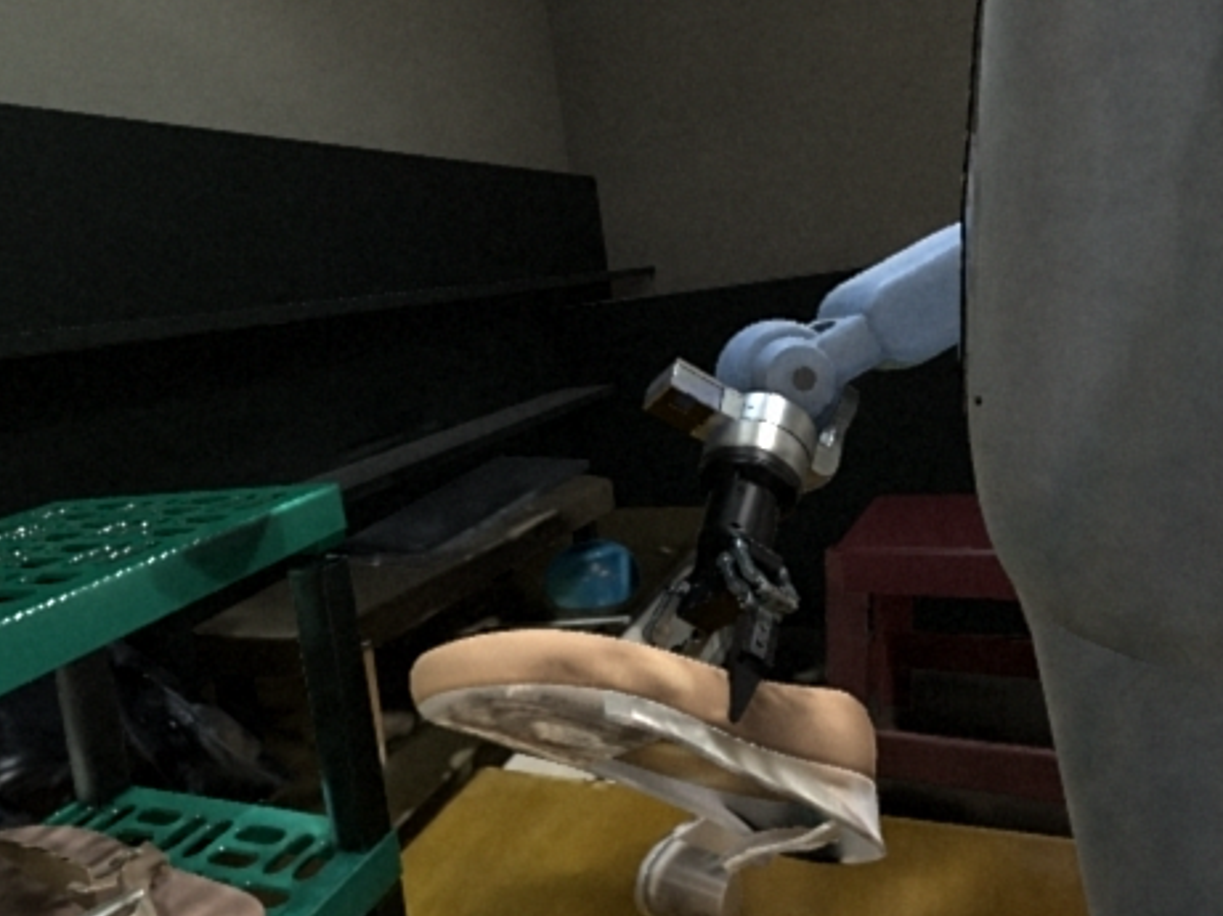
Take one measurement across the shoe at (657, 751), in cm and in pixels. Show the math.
Actual size: about 26.0 cm
Endpoints: (411, 693), (877, 804)
Size in pixels = sqrt((877 - 411)^2 + (804 - 693)^2) = 479 px
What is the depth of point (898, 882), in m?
0.779
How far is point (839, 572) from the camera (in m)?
1.484
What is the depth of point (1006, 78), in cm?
24.4
